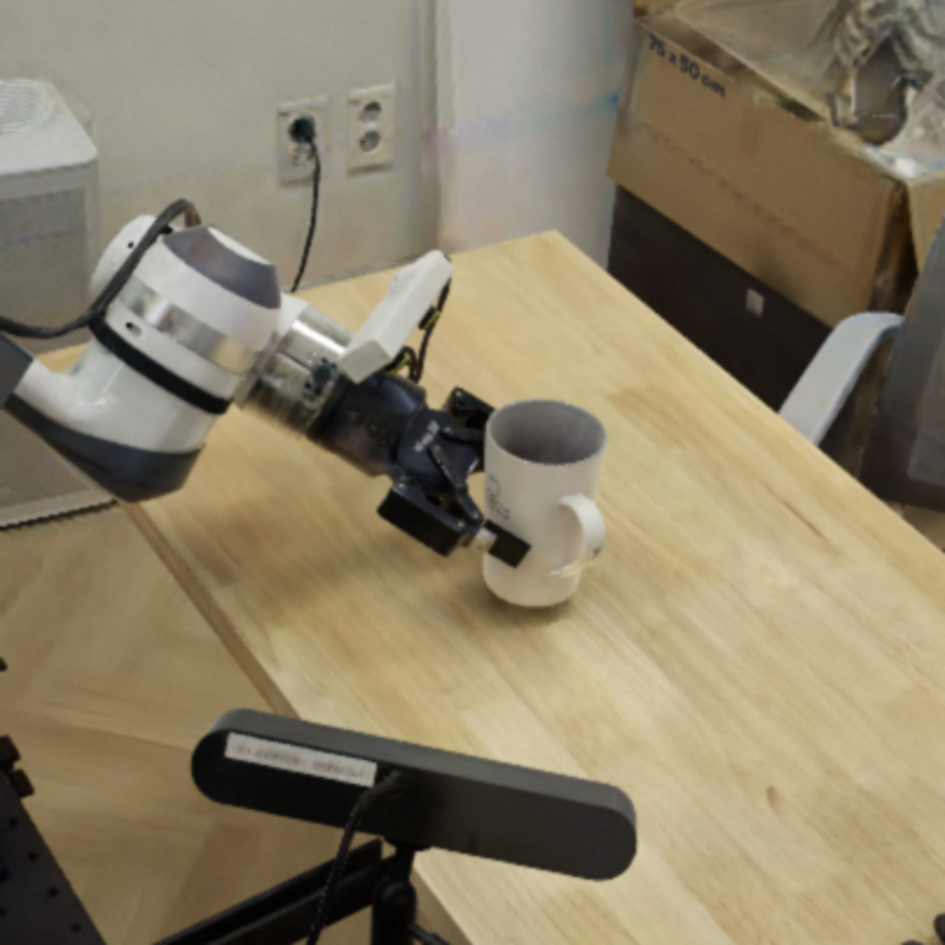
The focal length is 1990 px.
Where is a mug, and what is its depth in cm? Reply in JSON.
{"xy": [553, 443], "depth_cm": 141.3}
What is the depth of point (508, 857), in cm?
75.4
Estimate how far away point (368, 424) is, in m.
1.361
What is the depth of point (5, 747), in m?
1.256
